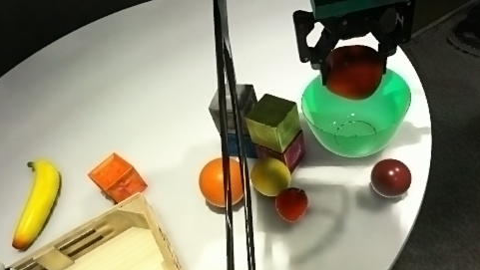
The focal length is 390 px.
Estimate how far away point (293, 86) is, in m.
0.720
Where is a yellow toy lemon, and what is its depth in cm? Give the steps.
Pixel: (265, 171)
Edges: (254, 186), (286, 166)
Apparent size = sqrt((286 - 254)**2 + (186 - 166)**2) = 38 px
True size ~ 5.4 cm
Depth = focal length * true size / apparent size = 390 * 5.4 / 38 = 55.4 cm
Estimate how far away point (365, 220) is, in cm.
52.3
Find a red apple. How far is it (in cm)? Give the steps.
Pixel: (351, 74)
Edges: (354, 45), (354, 100)
Apparent size = 100 - 45 = 55 px
True size ~ 7.2 cm
Depth = focal length * true size / apparent size = 390 * 7.2 / 55 = 51.1 cm
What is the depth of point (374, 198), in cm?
54.1
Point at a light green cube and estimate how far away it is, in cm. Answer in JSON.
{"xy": [274, 124], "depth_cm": 52.2}
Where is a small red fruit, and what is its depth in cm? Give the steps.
Pixel: (285, 199)
Edges: (279, 215), (304, 190)
Apparent size = sqrt((304 - 279)**2 + (215 - 190)**2) = 35 px
True size ~ 4.7 cm
Depth = focal length * true size / apparent size = 390 * 4.7 / 35 = 52.4 cm
